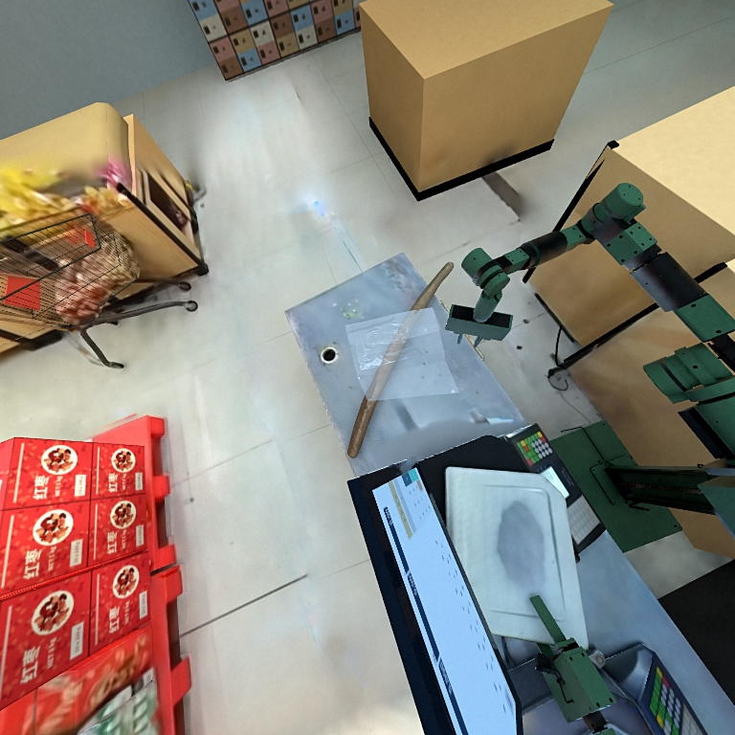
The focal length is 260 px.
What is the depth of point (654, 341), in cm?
115.1
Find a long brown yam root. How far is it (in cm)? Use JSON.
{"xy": [370, 408], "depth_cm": 92.2}
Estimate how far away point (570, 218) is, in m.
1.398
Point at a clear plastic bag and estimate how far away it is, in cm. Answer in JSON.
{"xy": [409, 353], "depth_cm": 96.7}
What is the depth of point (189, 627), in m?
1.488
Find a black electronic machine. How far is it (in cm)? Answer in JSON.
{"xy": [434, 647], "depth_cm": 28.6}
